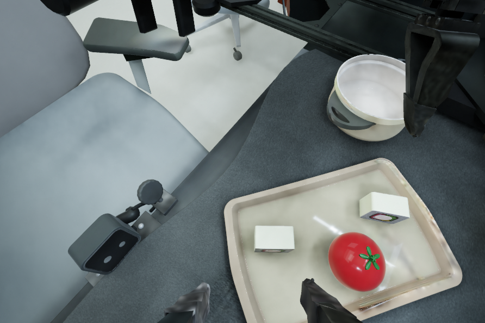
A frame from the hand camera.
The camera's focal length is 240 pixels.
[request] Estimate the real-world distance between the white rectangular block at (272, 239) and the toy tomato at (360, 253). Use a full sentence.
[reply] Between the white rectangular block at (272, 239) and the toy tomato at (360, 253), the distance is 7.8 cm.
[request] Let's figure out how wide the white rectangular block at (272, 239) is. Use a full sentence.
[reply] The span of the white rectangular block at (272, 239) from edge to edge is 3.8 cm.
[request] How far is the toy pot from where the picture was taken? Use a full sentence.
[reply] Relative to the camera, the toy pot sits at a depth of 35.1 cm.
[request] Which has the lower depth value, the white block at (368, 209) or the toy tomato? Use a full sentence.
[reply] Of the two, the white block at (368, 209) and the toy tomato, the one nearest the camera is the toy tomato.
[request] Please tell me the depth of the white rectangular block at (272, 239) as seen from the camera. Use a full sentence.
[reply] The depth of the white rectangular block at (272, 239) is 22.6 cm.
